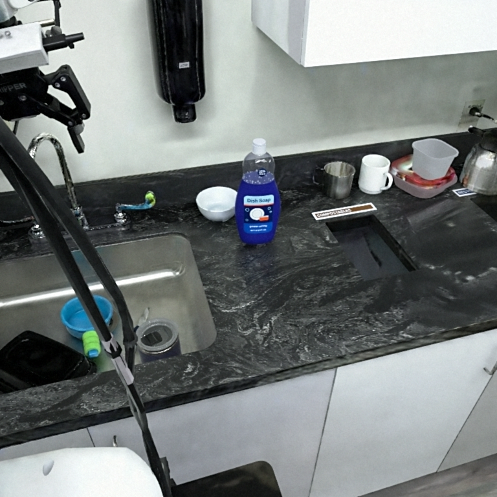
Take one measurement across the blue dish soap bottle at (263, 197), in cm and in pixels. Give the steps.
Physical span ≈ 10.6 cm
Opposite edges: (235, 197), (280, 197)
Span in the image = 280 − 235 = 45 px
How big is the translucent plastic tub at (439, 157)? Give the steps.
Physical span ≈ 11.7 cm
Opposite edges: (412, 147), (448, 168)
Span in the image = √((448 − 412)² + (168 − 147)²) = 42 px
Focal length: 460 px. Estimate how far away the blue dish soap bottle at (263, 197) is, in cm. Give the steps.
Depth = focal length × physical span ÷ span in the image = 460 × 10.6 ÷ 45 = 108.4 cm
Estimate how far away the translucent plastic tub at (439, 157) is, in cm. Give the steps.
Depth = focal length × physical span ÷ span in the image = 460 × 11.7 ÷ 42 = 128.1 cm
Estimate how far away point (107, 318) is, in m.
1.114
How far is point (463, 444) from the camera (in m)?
1.394
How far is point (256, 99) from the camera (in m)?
1.183
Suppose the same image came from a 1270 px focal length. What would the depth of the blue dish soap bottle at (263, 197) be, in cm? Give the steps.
Depth = focal length × physical span ÷ span in the image = 1270 × 10.6 ÷ 45 = 299.2 cm
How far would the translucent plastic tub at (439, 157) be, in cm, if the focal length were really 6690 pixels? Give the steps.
Depth = focal length × physical span ÷ span in the image = 6690 × 11.7 ÷ 42 = 1863.6 cm
